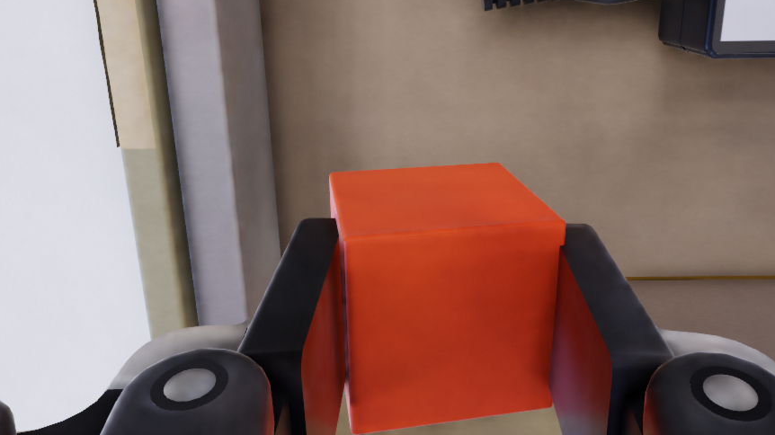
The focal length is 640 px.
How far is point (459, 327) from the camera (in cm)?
8.5
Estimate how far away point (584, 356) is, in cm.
7.0
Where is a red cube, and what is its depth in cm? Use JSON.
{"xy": [436, 314], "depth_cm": 8.4}
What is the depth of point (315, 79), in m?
0.166
